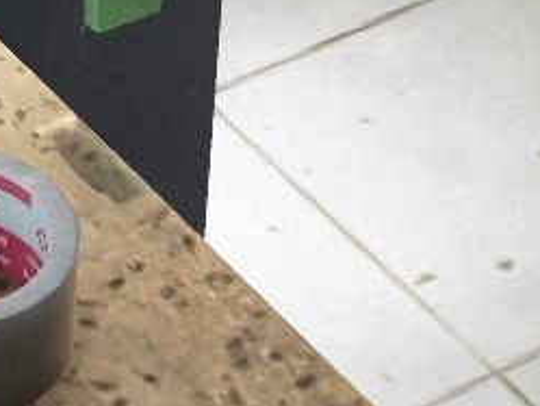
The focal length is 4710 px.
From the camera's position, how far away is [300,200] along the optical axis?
2960mm

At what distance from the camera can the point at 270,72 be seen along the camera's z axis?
3.05 m

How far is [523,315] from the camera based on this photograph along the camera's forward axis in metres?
2.89

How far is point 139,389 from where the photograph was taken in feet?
5.54

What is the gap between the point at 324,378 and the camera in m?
1.70

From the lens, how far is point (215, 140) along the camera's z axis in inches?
118.05

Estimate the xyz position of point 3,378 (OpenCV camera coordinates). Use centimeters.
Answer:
(-9.4, 6.2, 165.9)

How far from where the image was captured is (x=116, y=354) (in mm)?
1701

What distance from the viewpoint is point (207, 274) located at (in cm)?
173.6

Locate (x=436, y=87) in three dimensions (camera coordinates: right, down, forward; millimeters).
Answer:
(108, -74, 3051)

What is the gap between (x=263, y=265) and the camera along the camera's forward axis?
2.91 m
